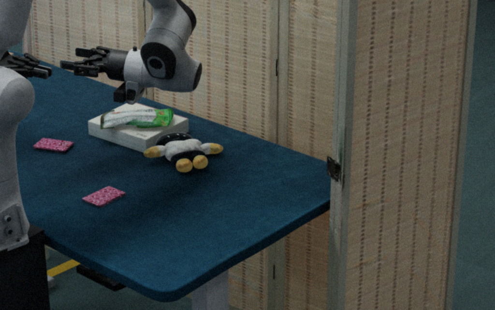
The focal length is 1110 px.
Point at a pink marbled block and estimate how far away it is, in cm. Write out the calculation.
Position in the image: (42, 144)
Opposite edges: (36, 142), (70, 146)
Apparent size = √((70 − 36)² + (146 − 142)²) = 34 px
Real size ≈ 9.2 cm
Distance from the camera = focal length × real size / apparent size = 1110 × 9.2 / 34 = 300.4 cm
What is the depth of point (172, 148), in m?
2.741
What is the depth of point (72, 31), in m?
3.376
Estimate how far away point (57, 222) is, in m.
2.483
